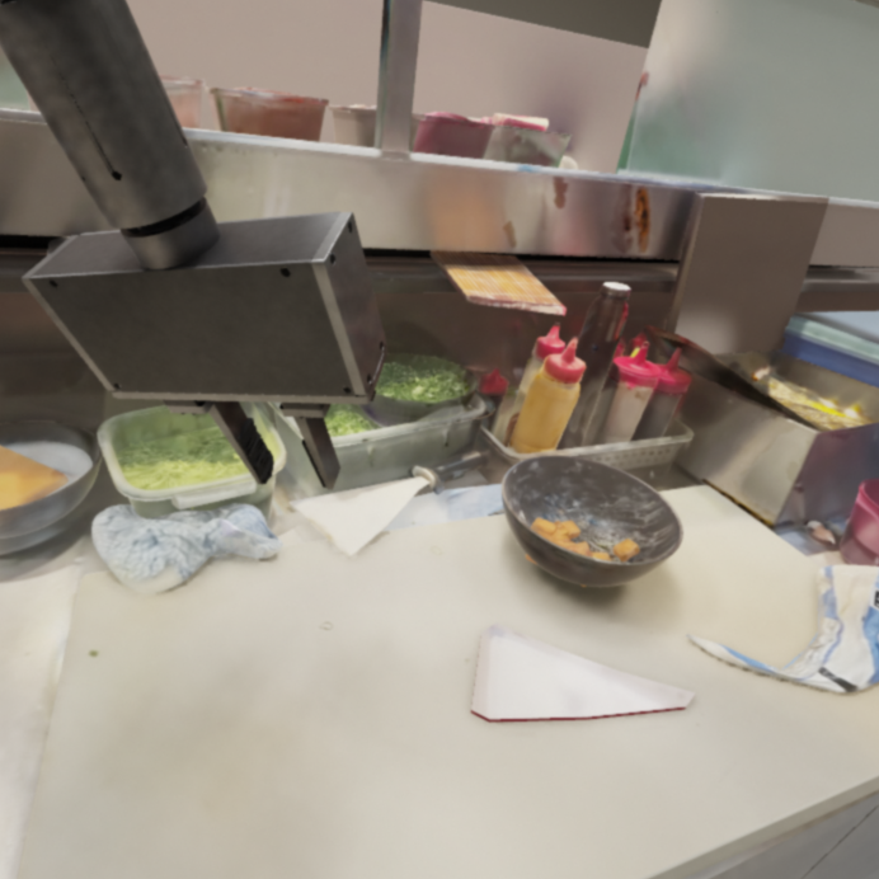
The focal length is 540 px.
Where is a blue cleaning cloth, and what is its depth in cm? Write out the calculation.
Position in the image: (144, 560)
Endpoints: (96, 549), (281, 547)
Size in the image = √((281 - 96)² + (549 - 547)²) = 185 px
Actual size ≈ 16.4 cm
Distance = focal length × actual size / size in the image = 540 × 16.4 / 185 = 47.9 cm
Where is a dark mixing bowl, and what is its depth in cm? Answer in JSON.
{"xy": [603, 489], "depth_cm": 59.7}
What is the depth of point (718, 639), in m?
0.483
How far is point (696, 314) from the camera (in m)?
0.777
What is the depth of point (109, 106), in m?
0.196
